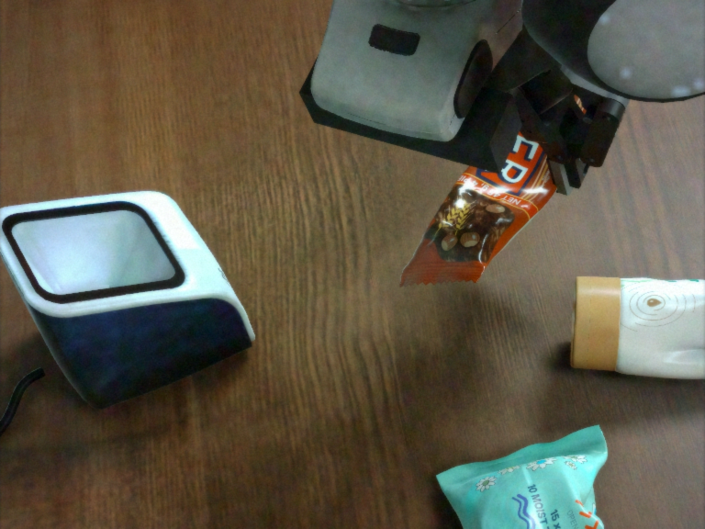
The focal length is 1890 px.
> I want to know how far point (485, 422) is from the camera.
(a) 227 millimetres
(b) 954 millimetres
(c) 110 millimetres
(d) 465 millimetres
(b)
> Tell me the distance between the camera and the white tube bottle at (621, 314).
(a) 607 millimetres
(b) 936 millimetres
(b)
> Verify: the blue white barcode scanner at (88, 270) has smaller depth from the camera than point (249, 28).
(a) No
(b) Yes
(b)
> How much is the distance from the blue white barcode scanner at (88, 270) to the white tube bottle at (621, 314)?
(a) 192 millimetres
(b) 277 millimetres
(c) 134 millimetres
(b)
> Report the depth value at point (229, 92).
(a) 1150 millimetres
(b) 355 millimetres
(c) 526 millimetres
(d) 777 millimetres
(a)
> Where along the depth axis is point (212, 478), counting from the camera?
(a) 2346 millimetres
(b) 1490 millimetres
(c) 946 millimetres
(c)
